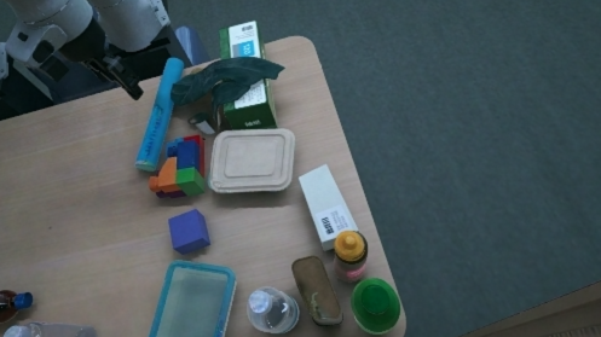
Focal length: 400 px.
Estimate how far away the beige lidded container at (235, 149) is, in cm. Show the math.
Real size ~ 16.4 cm
Edge pixels: (210, 162), (293, 159)
Apparent size = sqrt((293 - 210)**2 + (162 - 159)**2) = 83 px
Distance = focal length * real size / apparent size = 400 * 16.4 / 83 = 79.0 cm
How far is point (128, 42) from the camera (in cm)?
104.7
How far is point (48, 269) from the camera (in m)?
0.814
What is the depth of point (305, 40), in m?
0.959
